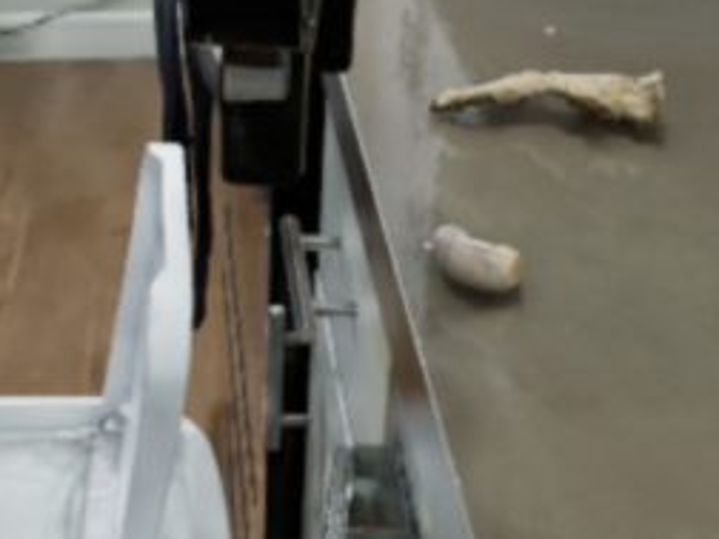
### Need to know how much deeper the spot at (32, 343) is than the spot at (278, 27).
Around 172.0 cm deeper.

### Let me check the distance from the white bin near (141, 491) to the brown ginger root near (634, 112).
Somewhere around 31.6 cm.

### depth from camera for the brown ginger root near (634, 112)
Its depth is about 61.2 cm.

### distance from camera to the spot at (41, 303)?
211.0 cm.

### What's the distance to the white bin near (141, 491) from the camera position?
The white bin near (141, 491) sits about 65.9 cm away.

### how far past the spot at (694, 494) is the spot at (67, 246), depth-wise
About 188.0 cm further away.

